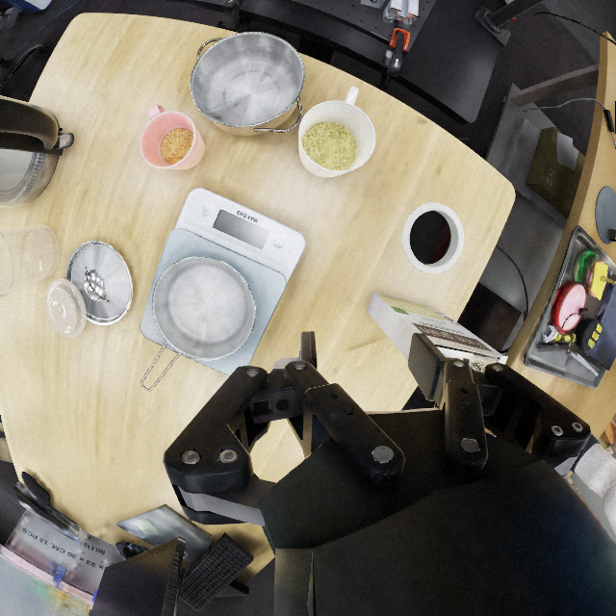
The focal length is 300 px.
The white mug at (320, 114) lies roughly 0.239 meters from the fingertips.
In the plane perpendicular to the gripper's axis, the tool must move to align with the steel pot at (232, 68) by 0.124 meters left and 0.264 meters up.
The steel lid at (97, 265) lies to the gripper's left.
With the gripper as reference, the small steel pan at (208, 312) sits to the left.
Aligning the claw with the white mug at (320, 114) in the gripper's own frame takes 0.018 meters left and 0.179 meters up.
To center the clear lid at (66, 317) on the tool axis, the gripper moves 0.373 meters left and 0.042 meters down.
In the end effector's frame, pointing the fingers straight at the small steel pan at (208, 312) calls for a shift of 0.150 meters left and 0.038 meters down.
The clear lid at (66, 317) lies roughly 0.406 meters from the fingertips.
